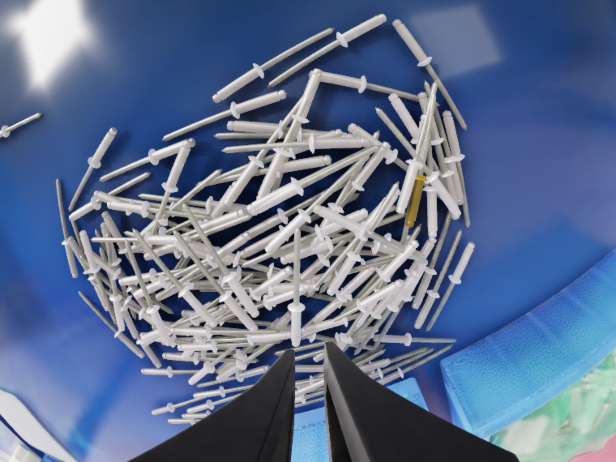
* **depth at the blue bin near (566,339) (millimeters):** 96
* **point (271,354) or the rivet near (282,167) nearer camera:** rivet near (282,167)
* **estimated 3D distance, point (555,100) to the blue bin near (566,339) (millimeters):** 109
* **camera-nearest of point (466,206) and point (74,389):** point (466,206)
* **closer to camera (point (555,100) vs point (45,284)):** point (555,100)
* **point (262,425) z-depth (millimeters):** 44
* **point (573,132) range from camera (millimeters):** 93
